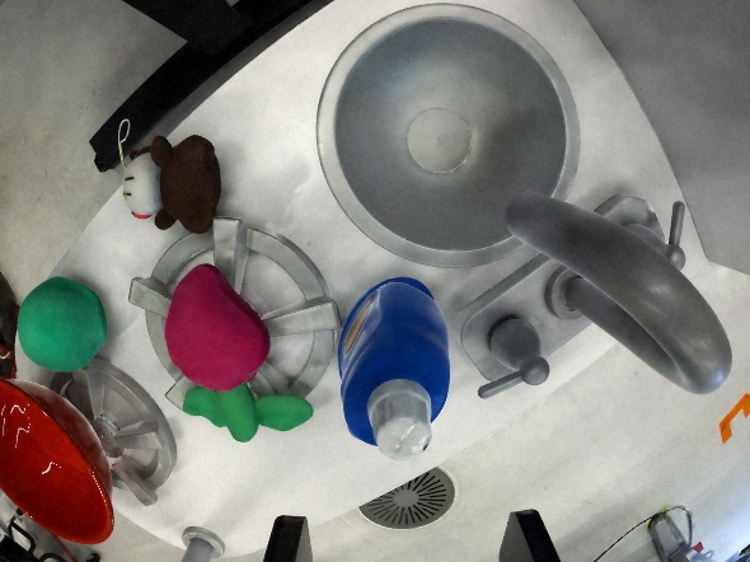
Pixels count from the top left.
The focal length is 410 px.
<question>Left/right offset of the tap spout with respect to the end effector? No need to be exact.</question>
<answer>The left/right displacement of the tap spout relative to the tool tip is 0.07 m to the right.</answer>
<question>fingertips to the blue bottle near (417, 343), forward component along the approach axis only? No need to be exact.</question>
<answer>The approach-axis offset between the TCP and the blue bottle near (417, 343) is 0.08 m.</answer>
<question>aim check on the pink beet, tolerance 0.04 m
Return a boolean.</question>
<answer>False</answer>
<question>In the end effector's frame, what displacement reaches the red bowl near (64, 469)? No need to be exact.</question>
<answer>The hand-frame displacement from the fingertips to the red bowl near (64, 469) is 0.29 m to the left, 0.14 m down and 0.14 m forward.</answer>
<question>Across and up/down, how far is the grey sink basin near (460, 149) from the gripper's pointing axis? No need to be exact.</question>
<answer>In the gripper frame, pointing the fingers straight at the grey sink basin near (460, 149) calls for a shift of 0.06 m to the right and 0.11 m up.</answer>
